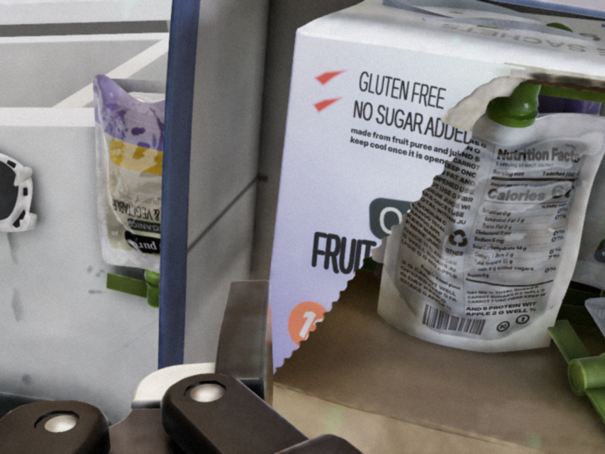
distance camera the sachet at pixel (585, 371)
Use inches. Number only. 13
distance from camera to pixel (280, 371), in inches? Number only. 13
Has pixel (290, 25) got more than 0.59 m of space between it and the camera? no
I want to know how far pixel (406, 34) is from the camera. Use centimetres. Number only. 29
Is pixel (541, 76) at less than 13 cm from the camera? no
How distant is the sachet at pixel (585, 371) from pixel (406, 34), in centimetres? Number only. 15
